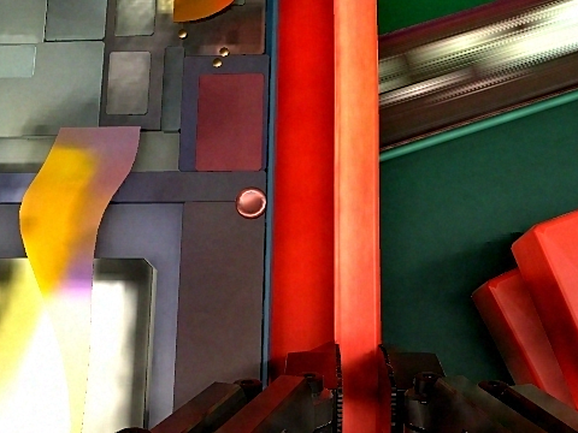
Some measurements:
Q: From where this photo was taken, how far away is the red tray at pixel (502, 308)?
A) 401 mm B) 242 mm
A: B)
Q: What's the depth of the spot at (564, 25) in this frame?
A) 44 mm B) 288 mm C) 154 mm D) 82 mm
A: B)
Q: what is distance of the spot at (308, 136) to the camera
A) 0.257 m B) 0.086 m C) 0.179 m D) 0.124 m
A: A)
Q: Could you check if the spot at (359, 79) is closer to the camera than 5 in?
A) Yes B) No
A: B)
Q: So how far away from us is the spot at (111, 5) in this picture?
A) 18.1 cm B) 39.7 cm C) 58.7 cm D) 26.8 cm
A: D)
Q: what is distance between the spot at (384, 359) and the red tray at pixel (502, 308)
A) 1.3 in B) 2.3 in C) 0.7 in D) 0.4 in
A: B)
